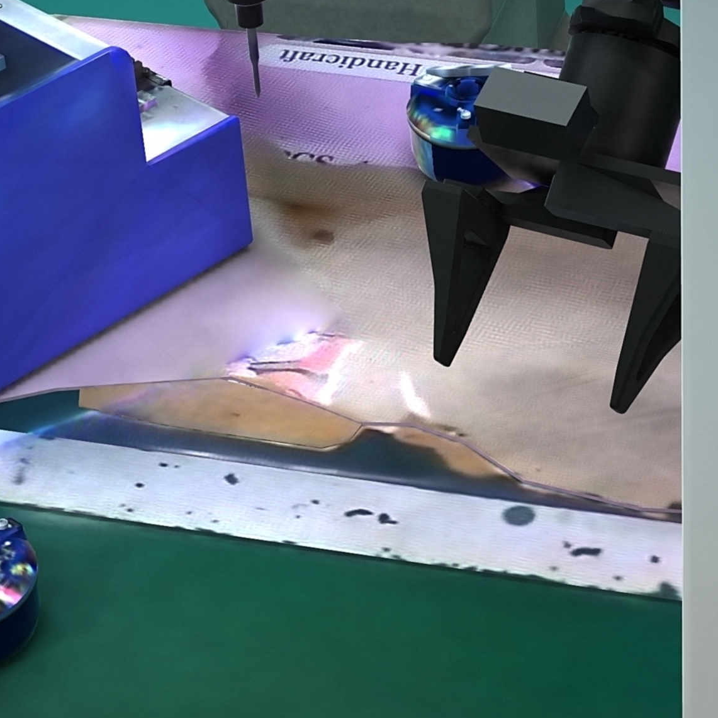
Prompt: Compute the norm of the vector from the spot at column 309, row 222 to the spot at column 240, row 311. Answer in metres. Digits only.
Response: 0.08

Prompt: Range to the spot at column 227, row 236 (metres)? Digits only.
Response: 1.42

Prompt: does the camera sit more than 3.5 meters from the spot at column 381, row 120
True or false?
Response: False.

Prompt: Along the camera's optical axis, how much farther is the spot at column 309, row 222 than the spot at column 484, row 131 (metres)? Digits only.
Response: 0.27

